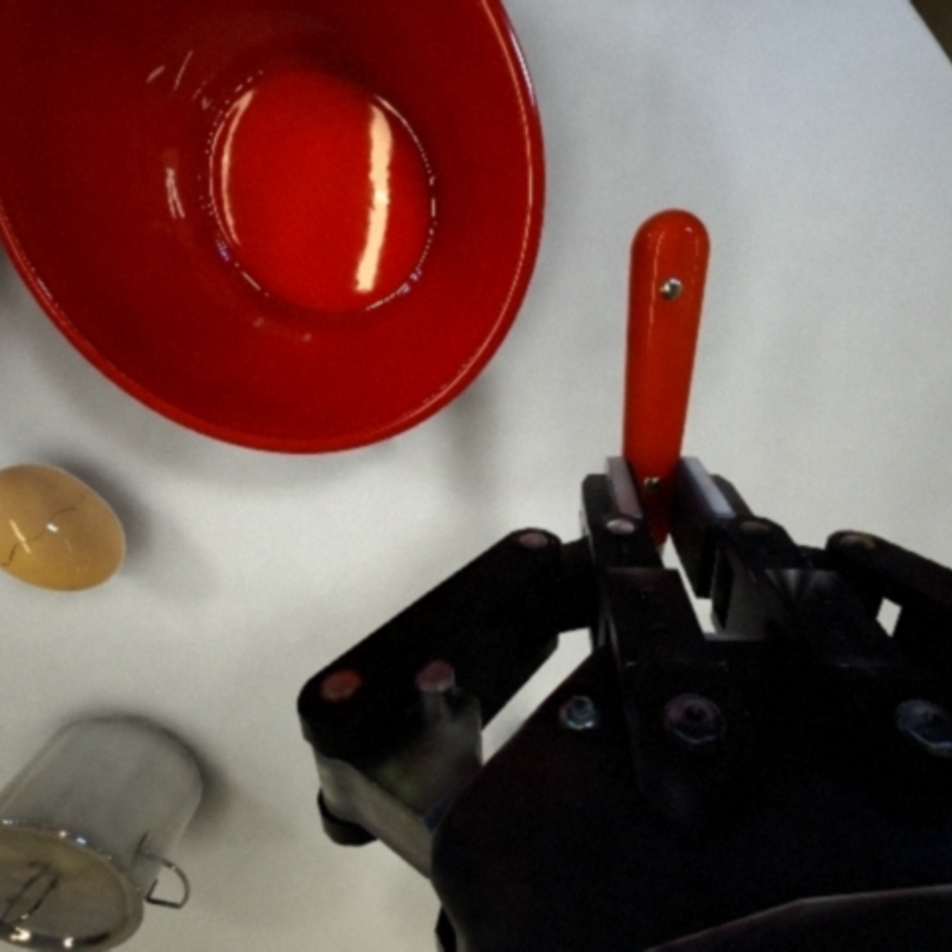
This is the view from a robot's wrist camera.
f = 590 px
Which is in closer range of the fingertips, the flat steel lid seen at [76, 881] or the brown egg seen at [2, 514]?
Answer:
The closer one is the brown egg.
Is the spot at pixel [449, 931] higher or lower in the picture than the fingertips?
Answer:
The spot at pixel [449, 931] is lower in the picture.
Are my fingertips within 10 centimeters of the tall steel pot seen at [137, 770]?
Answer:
no
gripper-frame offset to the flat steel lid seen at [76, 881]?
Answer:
Move the gripper 24.5 centimeters to the left, 21.8 centimeters down and 1.6 centimeters forward.
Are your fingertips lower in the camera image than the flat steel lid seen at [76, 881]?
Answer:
No.
